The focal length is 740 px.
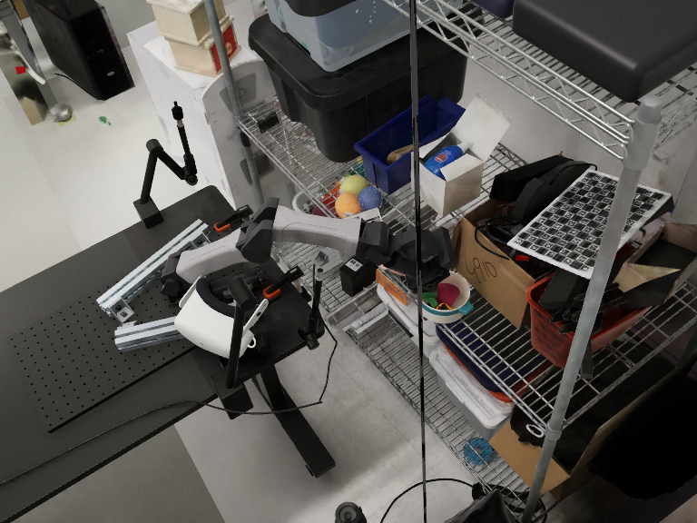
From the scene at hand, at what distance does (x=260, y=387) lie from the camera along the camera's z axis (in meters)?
2.392

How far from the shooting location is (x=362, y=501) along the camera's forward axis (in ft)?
7.421

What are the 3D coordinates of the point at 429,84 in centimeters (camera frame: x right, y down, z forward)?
(23.1, -50.2, 210.0)

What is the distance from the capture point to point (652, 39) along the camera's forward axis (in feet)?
3.017

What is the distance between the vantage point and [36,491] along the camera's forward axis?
5.098 feet

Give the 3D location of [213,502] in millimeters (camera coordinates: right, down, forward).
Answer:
(-420, 751, 2302)

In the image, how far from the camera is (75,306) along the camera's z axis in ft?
6.018

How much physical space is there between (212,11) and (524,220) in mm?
1013

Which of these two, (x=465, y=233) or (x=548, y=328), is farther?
(x=465, y=233)

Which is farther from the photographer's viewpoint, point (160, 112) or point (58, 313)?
point (160, 112)

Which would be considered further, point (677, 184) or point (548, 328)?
point (677, 184)

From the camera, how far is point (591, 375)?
139.3cm

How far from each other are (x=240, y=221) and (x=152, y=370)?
48.1cm

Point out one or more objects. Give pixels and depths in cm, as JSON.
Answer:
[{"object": "white cardboard box", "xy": [482, 114], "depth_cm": 190.9}]

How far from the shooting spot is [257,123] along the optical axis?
2.197 metres

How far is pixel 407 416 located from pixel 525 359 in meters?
0.524

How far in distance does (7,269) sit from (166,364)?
1593 mm

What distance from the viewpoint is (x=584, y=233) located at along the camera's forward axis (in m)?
1.502
